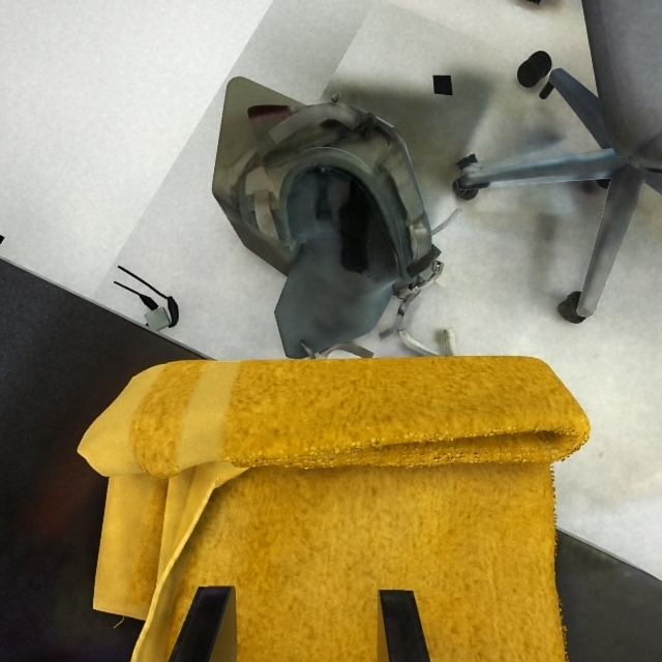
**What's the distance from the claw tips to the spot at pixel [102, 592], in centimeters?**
Something like 11.8 centimeters.

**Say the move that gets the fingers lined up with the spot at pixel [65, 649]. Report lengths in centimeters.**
Roughly 10.6 centimeters to the left and 8.3 centimeters down.

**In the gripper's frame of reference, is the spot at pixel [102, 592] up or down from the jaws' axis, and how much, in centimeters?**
For the arm to point straight at the spot at pixel [102, 592], its up/down shift in the gripper's own frame is 5.5 centimeters down.

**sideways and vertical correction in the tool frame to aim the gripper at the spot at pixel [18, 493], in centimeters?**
To center the spot at pixel [18, 493] on the tool axis, the gripper moves 13.4 centimeters to the left and 2.4 centimeters down.

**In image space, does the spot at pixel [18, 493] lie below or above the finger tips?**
The spot at pixel [18, 493] appears above the finger tips in the photo.

